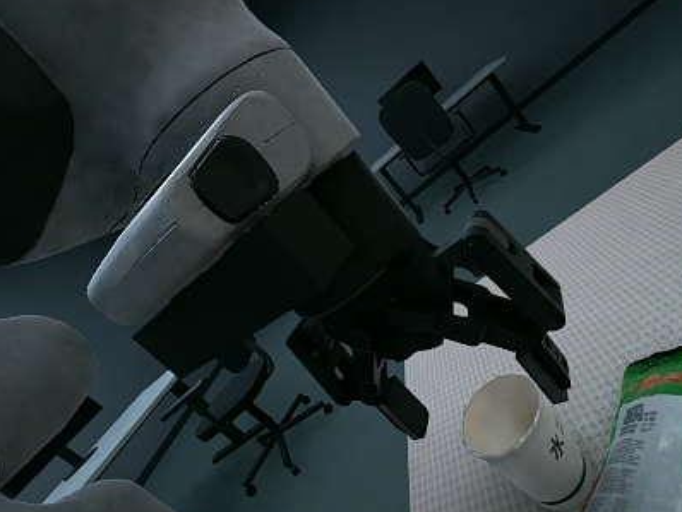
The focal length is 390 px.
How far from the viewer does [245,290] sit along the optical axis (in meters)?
0.121

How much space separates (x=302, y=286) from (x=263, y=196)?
0.114ft

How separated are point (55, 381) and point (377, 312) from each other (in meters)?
0.286

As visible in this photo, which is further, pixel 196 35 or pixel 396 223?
pixel 396 223

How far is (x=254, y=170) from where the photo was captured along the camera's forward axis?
5.12 inches

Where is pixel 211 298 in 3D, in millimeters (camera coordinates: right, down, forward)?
(-41, 14, 129)

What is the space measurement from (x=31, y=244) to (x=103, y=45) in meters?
0.090

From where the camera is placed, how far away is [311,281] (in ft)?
0.358

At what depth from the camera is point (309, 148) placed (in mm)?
147

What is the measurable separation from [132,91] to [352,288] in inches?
4.23

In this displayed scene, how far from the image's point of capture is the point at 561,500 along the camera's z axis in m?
0.271

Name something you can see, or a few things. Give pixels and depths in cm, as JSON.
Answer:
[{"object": "white paper cup", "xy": [545, 464], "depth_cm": 25.9}]

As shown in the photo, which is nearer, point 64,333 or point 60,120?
point 60,120

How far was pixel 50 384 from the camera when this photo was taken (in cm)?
32.6

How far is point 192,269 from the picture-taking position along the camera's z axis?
0.381 feet

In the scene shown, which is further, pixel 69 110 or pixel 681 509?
pixel 681 509

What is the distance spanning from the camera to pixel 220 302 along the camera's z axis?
128 millimetres

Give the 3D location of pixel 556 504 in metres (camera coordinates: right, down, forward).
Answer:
(0.160, 0.185, 0.275)
